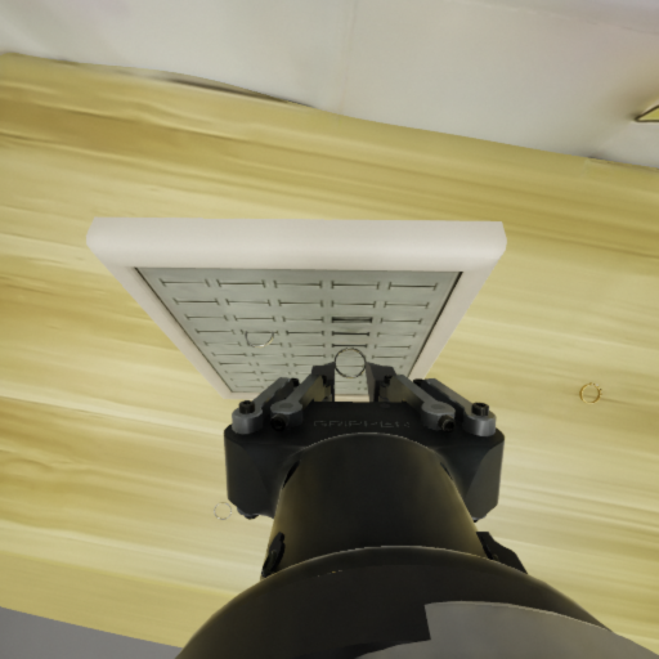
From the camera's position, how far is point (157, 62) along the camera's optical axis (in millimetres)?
357

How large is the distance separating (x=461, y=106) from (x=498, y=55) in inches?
2.24

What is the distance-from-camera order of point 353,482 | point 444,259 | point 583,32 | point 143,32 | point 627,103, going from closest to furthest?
point 353,482 → point 444,259 → point 583,32 → point 627,103 → point 143,32

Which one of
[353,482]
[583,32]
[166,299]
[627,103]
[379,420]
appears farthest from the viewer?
[627,103]

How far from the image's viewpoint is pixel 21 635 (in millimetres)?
1174

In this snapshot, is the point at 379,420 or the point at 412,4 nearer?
the point at 379,420

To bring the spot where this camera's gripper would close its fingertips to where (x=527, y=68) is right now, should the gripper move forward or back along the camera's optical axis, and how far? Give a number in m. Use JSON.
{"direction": "forward", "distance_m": 0.039}

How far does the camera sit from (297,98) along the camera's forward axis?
1.182ft

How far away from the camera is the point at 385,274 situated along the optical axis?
18.5cm

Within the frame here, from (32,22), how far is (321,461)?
1.547ft

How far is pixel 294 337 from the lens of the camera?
0.25 m

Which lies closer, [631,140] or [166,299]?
[166,299]

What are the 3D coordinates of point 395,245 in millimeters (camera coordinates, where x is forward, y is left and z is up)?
(167, -31, 39)

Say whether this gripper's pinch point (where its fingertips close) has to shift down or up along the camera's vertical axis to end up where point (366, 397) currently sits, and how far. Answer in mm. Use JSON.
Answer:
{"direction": "down", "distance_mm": 45}

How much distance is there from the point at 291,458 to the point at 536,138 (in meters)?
0.40

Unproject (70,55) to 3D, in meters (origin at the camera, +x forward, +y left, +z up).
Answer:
(0.360, 0.259, 0.273)

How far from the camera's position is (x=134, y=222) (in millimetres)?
175

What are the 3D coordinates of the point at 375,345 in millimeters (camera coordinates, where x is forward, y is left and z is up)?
(259, -33, -12)

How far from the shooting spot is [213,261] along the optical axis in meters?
0.17

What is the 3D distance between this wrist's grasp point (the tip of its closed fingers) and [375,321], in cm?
3.3

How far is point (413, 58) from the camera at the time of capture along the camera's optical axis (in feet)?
0.94

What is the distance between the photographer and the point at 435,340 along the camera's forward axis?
0.24m

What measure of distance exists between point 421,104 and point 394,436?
34.3 centimetres

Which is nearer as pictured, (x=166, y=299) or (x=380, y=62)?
(x=166, y=299)

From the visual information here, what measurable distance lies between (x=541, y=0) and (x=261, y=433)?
305mm

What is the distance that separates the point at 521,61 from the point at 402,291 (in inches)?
8.64

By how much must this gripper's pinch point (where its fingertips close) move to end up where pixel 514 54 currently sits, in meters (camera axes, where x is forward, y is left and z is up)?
(0.030, -0.123, 0.225)
